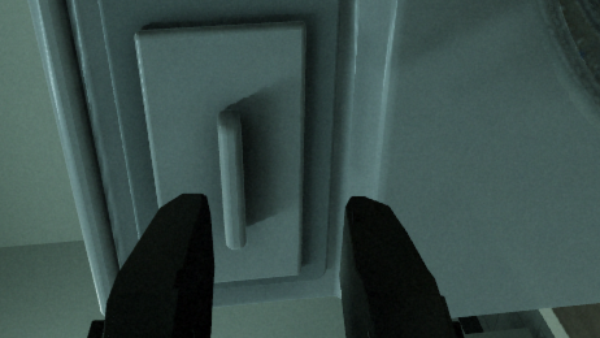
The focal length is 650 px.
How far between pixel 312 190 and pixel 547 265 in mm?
94

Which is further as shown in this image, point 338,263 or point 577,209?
point 338,263

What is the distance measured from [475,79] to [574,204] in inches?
2.69

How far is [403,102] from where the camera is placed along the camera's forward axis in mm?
194

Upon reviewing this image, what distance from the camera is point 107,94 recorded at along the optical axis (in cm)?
19.7

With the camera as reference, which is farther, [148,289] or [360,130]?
[360,130]

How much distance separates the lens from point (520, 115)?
20.4 centimetres

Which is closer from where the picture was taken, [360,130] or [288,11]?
[288,11]

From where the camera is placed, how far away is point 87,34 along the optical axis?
0.607 feet

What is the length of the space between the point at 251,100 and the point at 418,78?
0.165 feet

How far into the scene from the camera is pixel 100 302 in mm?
245

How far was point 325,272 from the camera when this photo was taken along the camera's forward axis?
252 millimetres

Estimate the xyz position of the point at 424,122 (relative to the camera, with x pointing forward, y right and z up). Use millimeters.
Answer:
(200, 38, 14)

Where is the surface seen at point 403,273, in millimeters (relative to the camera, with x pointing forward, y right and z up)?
(127, 20, -20)

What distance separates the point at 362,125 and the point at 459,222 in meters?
0.05

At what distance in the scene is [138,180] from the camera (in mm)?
213

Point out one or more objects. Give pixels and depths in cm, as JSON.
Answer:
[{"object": "washing machine soap drawer", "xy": [224, 116], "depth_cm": 19.4}]

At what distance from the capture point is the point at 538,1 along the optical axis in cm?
18.2
